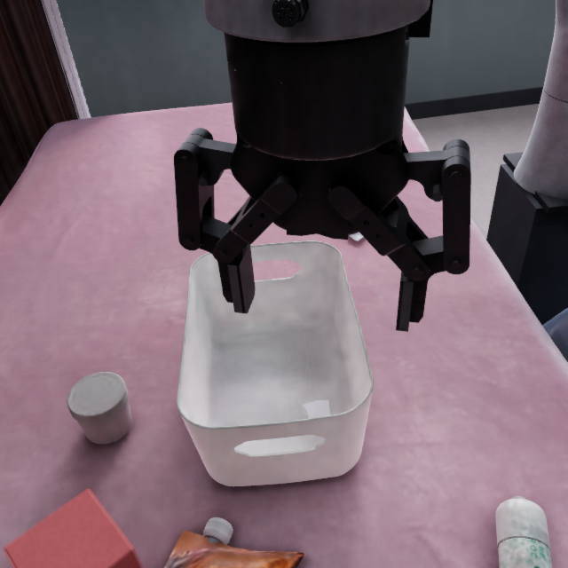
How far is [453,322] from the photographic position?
667 millimetres

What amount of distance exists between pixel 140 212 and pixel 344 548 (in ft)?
2.012

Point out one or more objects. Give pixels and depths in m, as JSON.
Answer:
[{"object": "white basket", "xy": [249, 391], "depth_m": 0.605}]

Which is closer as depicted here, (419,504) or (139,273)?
(419,504)

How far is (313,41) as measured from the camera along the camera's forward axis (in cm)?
19.4

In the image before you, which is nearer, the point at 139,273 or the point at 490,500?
the point at 490,500

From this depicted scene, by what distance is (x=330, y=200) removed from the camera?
259 millimetres

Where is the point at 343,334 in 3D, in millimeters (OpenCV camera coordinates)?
(63, 53, 610)

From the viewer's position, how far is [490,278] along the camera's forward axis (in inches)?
28.51

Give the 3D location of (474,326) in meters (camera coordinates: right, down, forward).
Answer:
(0.220, 0.049, 0.660)

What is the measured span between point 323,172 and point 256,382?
0.389 meters

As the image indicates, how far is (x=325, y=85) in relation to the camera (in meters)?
0.210

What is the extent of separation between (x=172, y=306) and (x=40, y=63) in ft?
2.774

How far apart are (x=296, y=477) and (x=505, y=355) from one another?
10.77 inches

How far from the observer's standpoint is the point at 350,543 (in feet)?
1.559

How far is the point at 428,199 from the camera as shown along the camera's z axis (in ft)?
2.882

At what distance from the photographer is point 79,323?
2.337 ft

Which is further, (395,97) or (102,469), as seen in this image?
(102,469)
